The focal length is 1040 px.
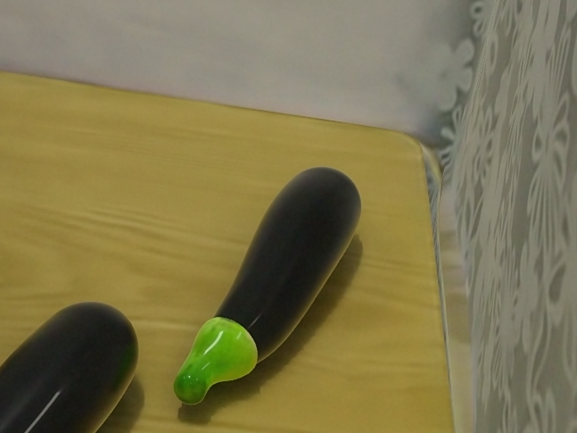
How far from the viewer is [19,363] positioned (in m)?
0.36

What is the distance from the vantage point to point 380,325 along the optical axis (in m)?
0.47

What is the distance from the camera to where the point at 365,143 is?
2.007ft

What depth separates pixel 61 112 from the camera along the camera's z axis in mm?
595

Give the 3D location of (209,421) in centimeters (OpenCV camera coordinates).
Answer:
(-3.1, 7.9, 40.1)

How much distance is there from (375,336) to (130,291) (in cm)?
11.0

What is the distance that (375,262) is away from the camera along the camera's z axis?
509mm

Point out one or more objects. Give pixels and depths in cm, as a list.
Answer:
- dark purple eggplant (259, 321): 41.6 cm

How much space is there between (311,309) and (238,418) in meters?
0.08

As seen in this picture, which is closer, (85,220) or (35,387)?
(35,387)

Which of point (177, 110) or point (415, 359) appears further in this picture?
point (177, 110)

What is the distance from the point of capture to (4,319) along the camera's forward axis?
435mm

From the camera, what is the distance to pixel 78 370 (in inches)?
14.11

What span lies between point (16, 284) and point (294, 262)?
0.408ft

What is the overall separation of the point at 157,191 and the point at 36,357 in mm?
190

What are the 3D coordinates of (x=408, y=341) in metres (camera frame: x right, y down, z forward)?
(0.052, 0.055, 0.461)

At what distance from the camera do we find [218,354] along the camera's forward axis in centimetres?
40.1

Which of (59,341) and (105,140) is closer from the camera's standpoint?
(59,341)
